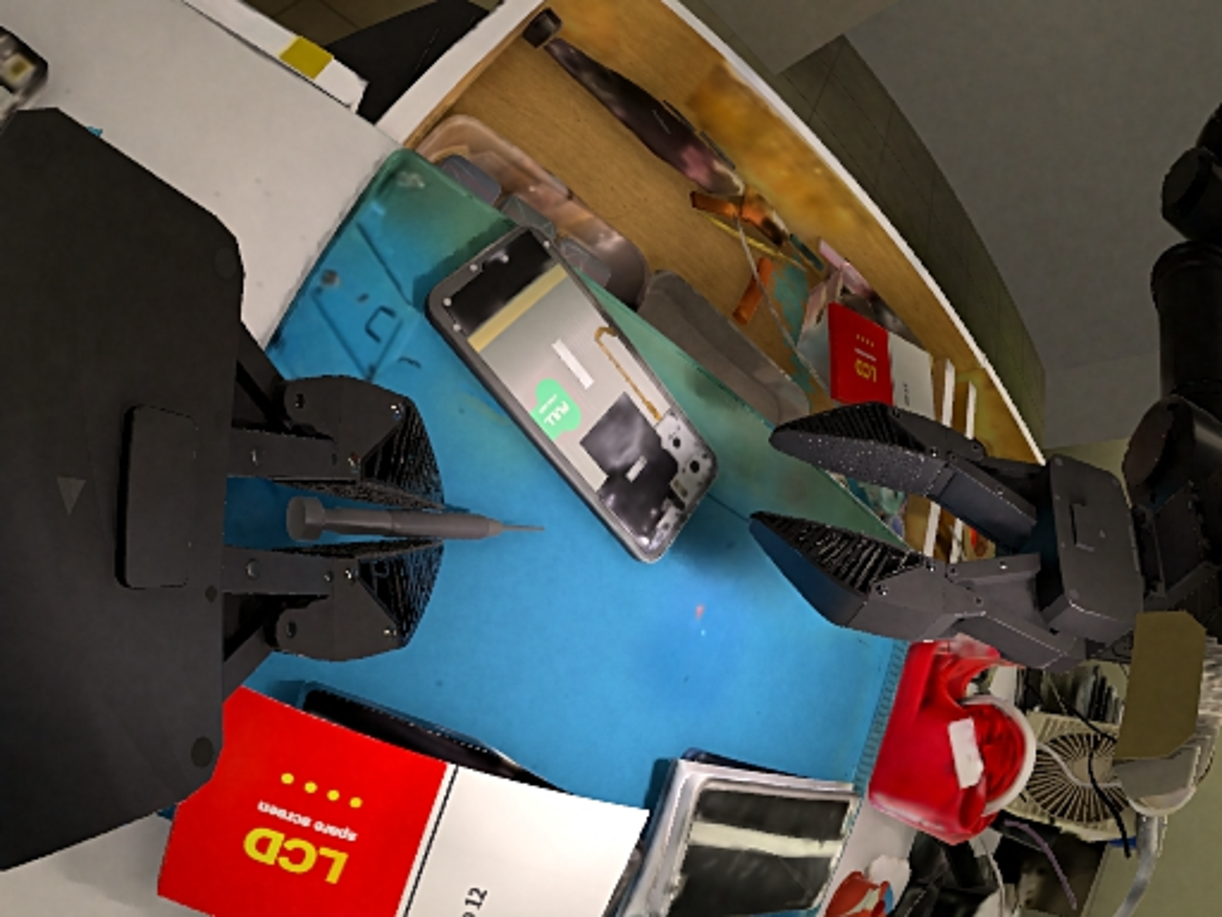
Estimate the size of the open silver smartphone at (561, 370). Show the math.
Physical span ≈ 15.5 cm
Edge pixels: (471, 257), (684, 524)
Span in the image = sqrt((684 - 471)^2 + (524 - 257)^2) = 342 px
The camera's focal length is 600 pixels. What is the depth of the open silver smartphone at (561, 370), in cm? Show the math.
Distance from the camera = focal length * physical span / span in the image = 600 * 15.5 / 342 = 27.2 cm
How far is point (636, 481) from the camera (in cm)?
26.9
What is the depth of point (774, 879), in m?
0.28
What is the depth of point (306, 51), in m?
0.20
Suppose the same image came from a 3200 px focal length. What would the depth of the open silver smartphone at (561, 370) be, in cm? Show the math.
Distance from the camera = focal length * physical span / span in the image = 3200 * 15.5 / 342 = 145.0 cm
